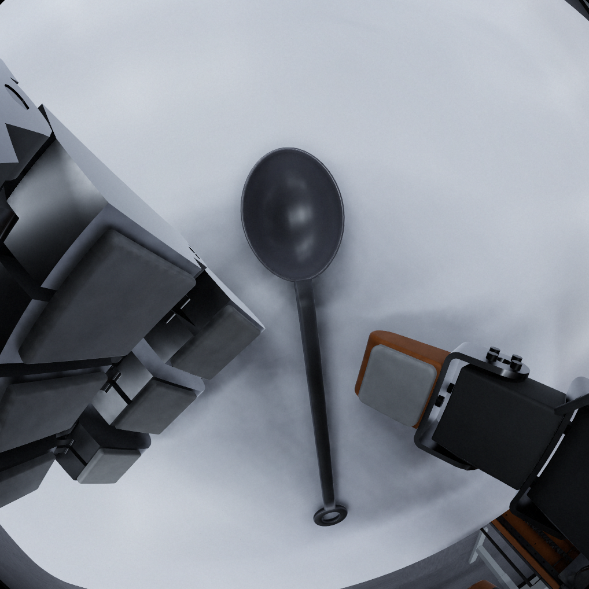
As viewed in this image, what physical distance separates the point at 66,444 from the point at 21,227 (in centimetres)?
9.4

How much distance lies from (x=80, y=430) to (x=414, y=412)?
0.12m

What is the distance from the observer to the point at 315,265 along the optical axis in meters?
0.12

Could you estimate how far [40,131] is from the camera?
0.69 inches

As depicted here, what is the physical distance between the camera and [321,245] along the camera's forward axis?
11.9 centimetres

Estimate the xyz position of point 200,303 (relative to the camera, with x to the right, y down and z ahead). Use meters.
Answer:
(-0.027, 0.003, 0.080)

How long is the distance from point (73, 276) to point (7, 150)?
2.3cm

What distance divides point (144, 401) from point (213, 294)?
4.4 cm

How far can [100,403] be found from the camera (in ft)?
0.26

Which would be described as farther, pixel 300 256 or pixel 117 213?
pixel 300 256

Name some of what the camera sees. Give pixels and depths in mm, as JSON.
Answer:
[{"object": "black spoon", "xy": [283, 234], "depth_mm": 122}]

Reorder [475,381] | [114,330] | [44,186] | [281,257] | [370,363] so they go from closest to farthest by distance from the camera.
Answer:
[44,186] < [114,330] < [475,381] < [370,363] < [281,257]

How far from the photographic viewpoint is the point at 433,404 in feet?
0.26

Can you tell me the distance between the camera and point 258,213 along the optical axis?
114mm

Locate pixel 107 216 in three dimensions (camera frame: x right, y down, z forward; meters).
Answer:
(-0.023, -0.009, 0.029)

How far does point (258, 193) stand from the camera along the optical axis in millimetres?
111

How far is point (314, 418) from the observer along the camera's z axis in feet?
0.40

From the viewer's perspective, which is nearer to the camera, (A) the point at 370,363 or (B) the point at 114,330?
(B) the point at 114,330
